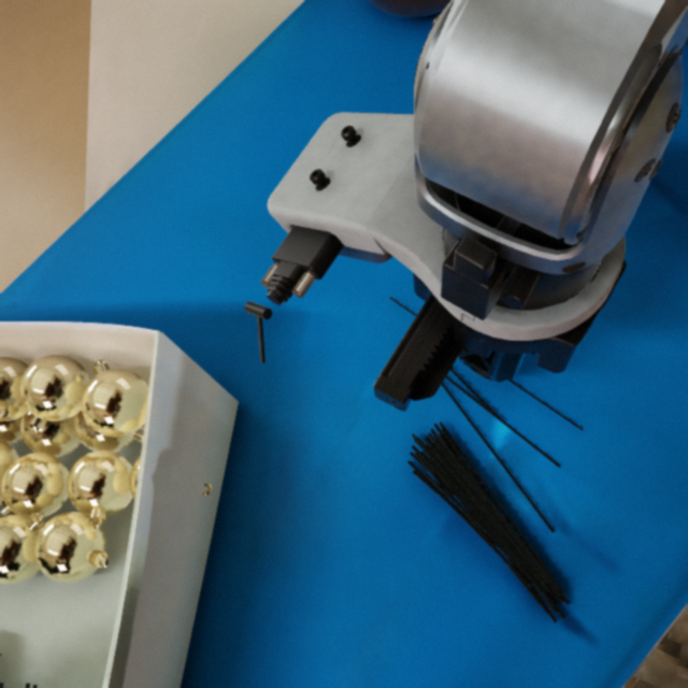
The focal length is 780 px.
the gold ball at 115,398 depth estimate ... 34 centimetres.
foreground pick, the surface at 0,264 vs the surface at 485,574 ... The surface at 485,574.
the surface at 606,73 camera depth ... 15 centimetres.
